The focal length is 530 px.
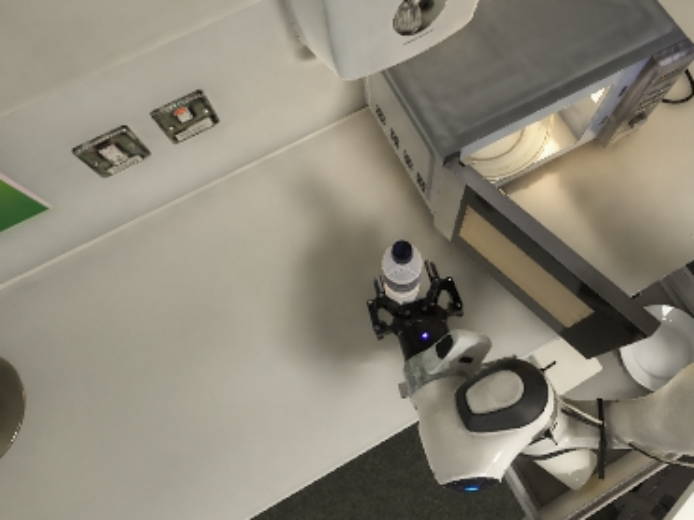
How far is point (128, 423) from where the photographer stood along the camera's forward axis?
36.77 inches

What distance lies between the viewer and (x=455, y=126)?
763mm

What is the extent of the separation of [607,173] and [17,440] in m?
1.156

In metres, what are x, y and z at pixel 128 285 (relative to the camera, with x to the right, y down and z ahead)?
(-0.392, 0.048, 1.012)

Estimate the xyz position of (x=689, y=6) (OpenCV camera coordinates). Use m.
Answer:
(0.734, -0.541, 1.082)

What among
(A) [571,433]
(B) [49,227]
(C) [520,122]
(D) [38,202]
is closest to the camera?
(A) [571,433]

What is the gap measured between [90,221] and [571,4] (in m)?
0.883

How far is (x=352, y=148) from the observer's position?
105.4cm

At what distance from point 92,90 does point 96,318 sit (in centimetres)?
43.0

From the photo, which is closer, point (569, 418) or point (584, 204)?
point (569, 418)

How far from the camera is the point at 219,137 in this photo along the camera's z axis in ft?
3.113

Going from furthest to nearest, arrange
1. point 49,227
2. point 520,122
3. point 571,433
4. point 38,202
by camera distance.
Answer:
point 49,227 > point 38,202 > point 520,122 > point 571,433

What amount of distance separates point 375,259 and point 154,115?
426mm

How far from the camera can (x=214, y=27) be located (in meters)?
0.743

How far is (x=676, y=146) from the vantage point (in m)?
0.988

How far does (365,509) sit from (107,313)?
3.569ft

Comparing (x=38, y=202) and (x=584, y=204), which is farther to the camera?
(x=584, y=204)

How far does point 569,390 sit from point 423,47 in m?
0.739

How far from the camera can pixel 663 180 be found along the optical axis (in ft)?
3.182

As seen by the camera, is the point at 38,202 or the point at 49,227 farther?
the point at 49,227

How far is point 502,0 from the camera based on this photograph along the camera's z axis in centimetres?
82.2

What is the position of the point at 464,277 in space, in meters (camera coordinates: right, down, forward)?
(0.219, 0.033, 0.952)

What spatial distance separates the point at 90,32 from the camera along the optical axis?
341 mm
